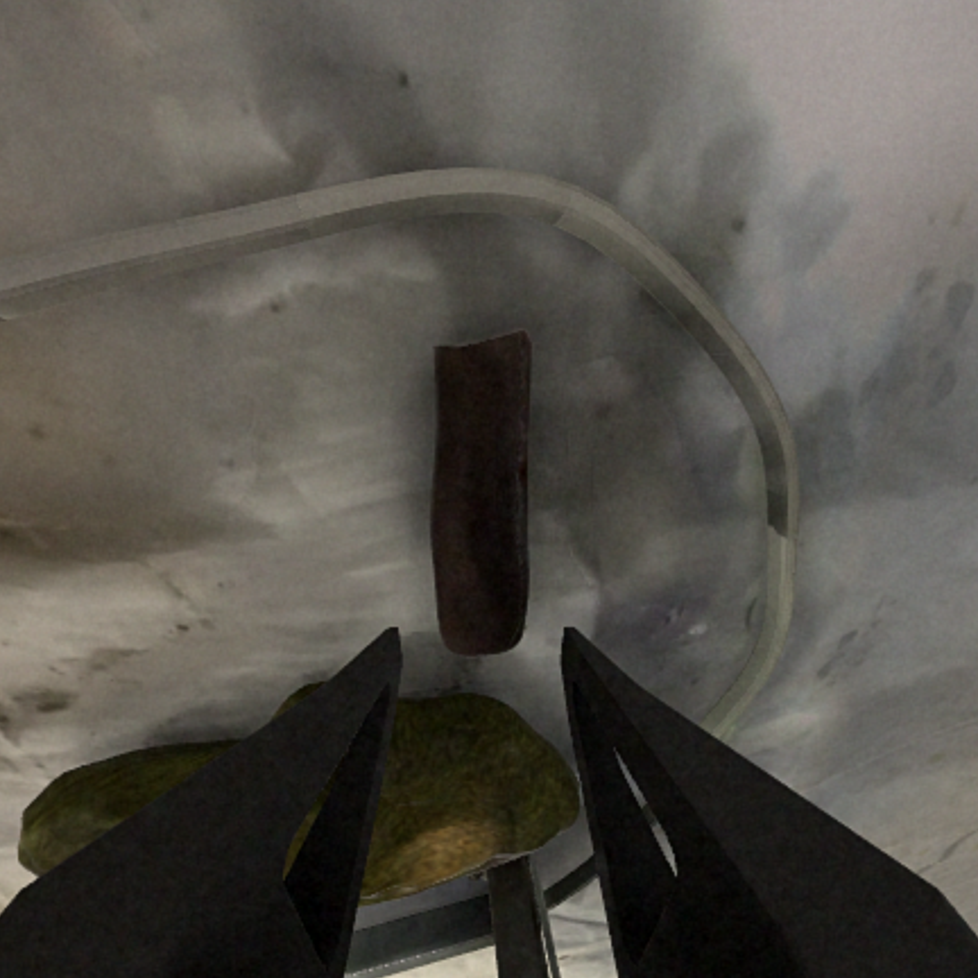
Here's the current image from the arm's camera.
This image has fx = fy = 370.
Query: For this image, determine the depth of the long thin strip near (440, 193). Reply in plain English.
Result: It's roughly 81 mm from the lens.
Query: how should u move the fingers to reach the dark brown block (side, height, depth)
Reply in plain English.
Result: To get to the dark brown block: 2 mm right, 34 mm up and 10 mm forward.
Query: Is the arm lined up on the long thin strip, give or take 50 mm?
Result: no
Query: how much to nudge the hand left or right for pixel (109, 478)
Reply in plain English.
Result: Approximately 106 mm left.
